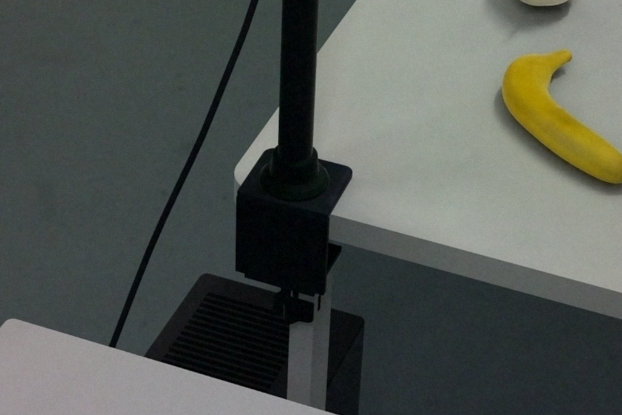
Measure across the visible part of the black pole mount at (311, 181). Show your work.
True size ≈ 7.6 cm
Opposite edges: (253, 166), (344, 190)
Apparent size = √((344 - 253)² + (190 - 166)²) = 94 px
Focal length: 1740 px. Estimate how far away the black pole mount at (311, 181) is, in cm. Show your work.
Depth = focal length × true size / apparent size = 1740 × 7.6 / 94 = 140.7 cm
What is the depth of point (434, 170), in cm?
138.6
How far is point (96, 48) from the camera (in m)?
2.869
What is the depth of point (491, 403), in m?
2.251
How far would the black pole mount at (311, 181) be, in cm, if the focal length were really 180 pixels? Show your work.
Depth = focal length × true size / apparent size = 180 × 7.6 / 94 = 14.6 cm
